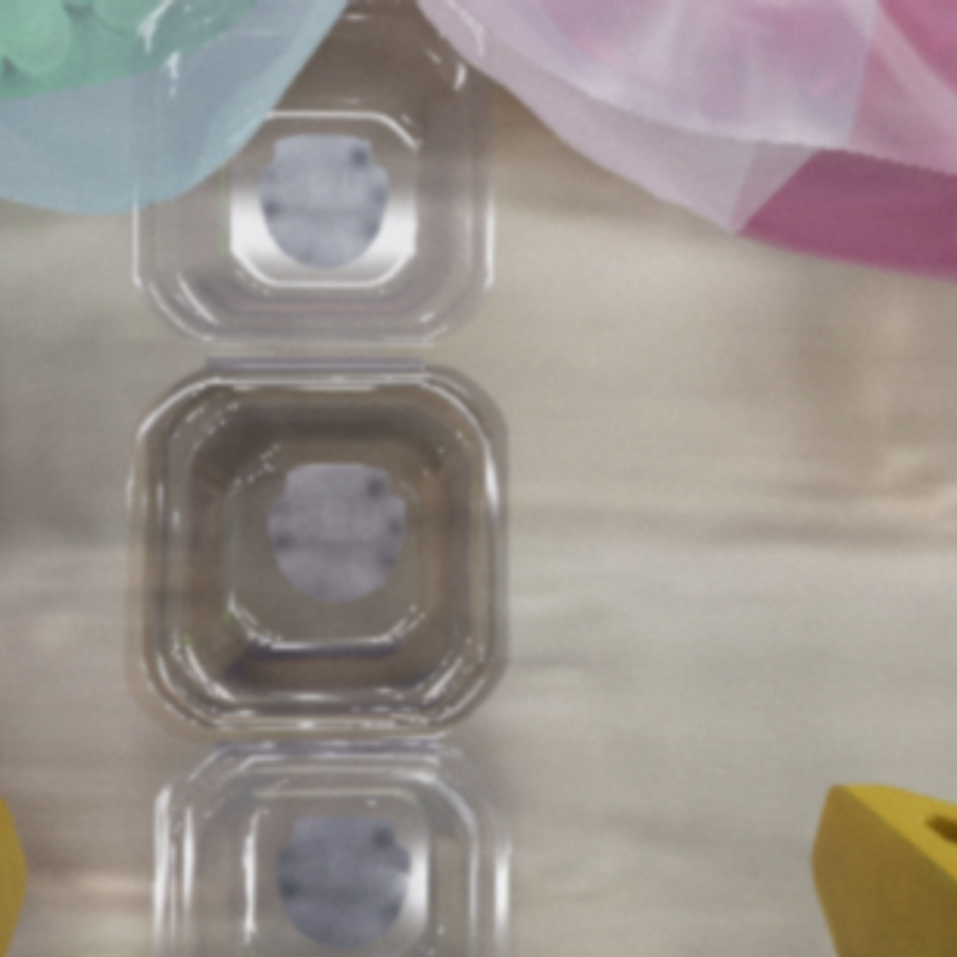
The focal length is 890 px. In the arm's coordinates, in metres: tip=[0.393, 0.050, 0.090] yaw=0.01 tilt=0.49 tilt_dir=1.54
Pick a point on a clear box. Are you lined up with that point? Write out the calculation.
Clear box: pixel (419, 880)
Going straight down, the gripper lands at: (407, 654)
Offset right in the picture ≈ 0.002 m
Offset up in the picture ≈ -0.058 m
Picture right, in the arm's axes = (cos(yaw), sin(yaw)) = (cos(0.01), sin(0.01)) = (1.000, 0.010)
Picture up, in the arm's axes = (-sin(yaw), cos(yaw)) = (-0.010, 1.000)
Move = offset right × picture right + offset up × picture up = 0.002 × (1.000, 0.010) + (-0.058) × (-0.010, 1.000) = (0.003, -0.058) m
Goal = tip + move = (0.393, 0.050) + (0.003, -0.058) = (0.396, -0.008) m
Length of the move = √(0.003² + (-0.058)²) = 0.058 m
Lined up (within 0.02 m)? 0.058 ≥ 0.02, so no
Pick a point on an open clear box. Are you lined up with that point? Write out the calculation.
Open clear box: pixel (388, 450)
Going straight down, the gripper lands at: (407, 654)
Offset right in the picture ≈ -0.005 m
Offset up in the picture ≈ 0.047 m
Picture right, in the arm's axes = (cos(yaw), sin(yaw)) = (cos(0.01), sin(0.01)) = (1.000, 0.010)
Picture up, in the arm's axes = (-sin(yaw), cos(yaw)) = (-0.010, 1.000)
Move = offset right × picture right + offset up × picture up = -0.005 × (1.000, 0.010) + 0.047 × (-0.010, 1.000) = (-0.005, 0.047) m
Goal = tip + move = (0.393, 0.050) + (-0.005, 0.047) = (0.388, 0.097) m
Length of the move = √((-0.005)² + 0.047²) = 0.047 m
Lined up (within 0.02 m)? 0.047 ≥ 0.02, so no
